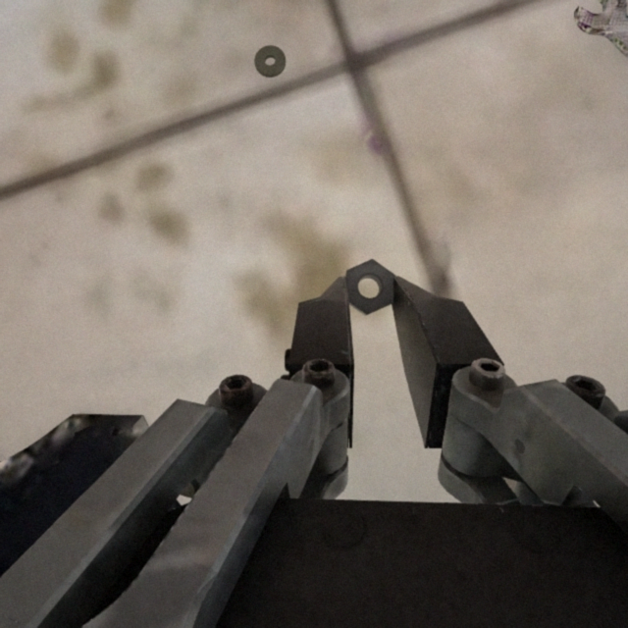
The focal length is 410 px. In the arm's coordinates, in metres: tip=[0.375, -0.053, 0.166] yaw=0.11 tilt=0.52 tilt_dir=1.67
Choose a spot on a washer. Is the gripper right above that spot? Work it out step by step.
Washer: at (259, 62)
Spot straight below the gripper: (354, 301)
Offset right in the image ≈ -0.048 m
Offset up in the image ≈ 0.121 m
Image right, in the arm's axes = (cos(yaw), sin(yaw)) = (cos(0.11), sin(0.11)) = (0.994, 0.110)
Image up, in the arm's axes = (-sin(yaw), cos(yaw)) = (-0.110, 0.994)
Move = offset right × image right + offset up × image up = -0.048 × (0.994, 0.110) + 0.121 × (-0.110, 0.994) = (-0.061, 0.115) m
Target = tip + move = (0.375, -0.053) + (-0.061, 0.115) = (0.314, 0.062) m
Length of the move = √((-0.061)² + 0.115²) = 0.130 m
Lined up (within 0.02 m)? 0.130 ≥ 0.02, so no
